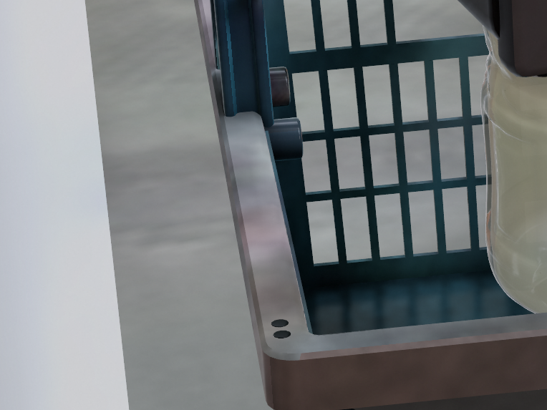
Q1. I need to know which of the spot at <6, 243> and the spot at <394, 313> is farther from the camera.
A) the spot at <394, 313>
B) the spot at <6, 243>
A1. A

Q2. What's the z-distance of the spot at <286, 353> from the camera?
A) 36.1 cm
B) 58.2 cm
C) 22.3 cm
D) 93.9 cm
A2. B

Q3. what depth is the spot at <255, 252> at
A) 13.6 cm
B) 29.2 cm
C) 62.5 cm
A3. C

